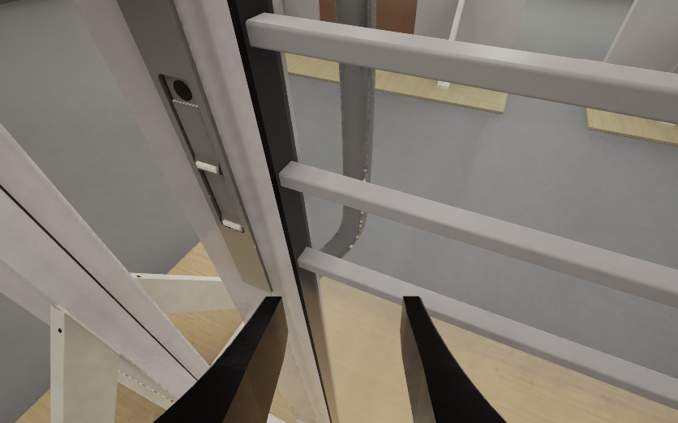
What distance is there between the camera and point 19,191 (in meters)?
0.404

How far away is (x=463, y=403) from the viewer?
78 mm

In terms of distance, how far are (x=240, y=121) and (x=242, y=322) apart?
3.588 feet

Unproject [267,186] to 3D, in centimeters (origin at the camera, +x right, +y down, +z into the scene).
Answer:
(-3.6, -1.2, 17.2)

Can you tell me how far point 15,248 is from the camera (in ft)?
1.334

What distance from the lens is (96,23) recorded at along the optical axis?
0.149m

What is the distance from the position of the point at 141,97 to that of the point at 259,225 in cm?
8.6

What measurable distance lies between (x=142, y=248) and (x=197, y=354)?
853mm

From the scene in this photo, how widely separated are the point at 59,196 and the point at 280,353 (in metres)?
0.450

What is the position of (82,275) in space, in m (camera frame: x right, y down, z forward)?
(-0.352, 0.089, 0.484)

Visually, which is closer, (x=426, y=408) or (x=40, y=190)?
(x=426, y=408)

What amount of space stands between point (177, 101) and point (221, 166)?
0.111 feet

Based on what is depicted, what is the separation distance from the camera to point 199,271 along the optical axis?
1.316 metres

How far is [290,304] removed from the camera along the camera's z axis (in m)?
0.257

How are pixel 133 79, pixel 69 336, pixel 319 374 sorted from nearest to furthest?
pixel 133 79 < pixel 319 374 < pixel 69 336

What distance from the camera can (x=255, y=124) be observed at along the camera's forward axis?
5.80 inches

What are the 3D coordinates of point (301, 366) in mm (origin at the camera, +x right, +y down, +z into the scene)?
(-40, 170, 359)

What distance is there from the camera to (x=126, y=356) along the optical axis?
0.590 m

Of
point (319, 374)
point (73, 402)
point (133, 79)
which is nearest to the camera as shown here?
point (133, 79)

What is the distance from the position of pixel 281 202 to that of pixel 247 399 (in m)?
0.107

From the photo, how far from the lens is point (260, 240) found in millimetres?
212

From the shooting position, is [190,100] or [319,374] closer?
[190,100]

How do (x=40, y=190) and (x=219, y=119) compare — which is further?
(x=40, y=190)
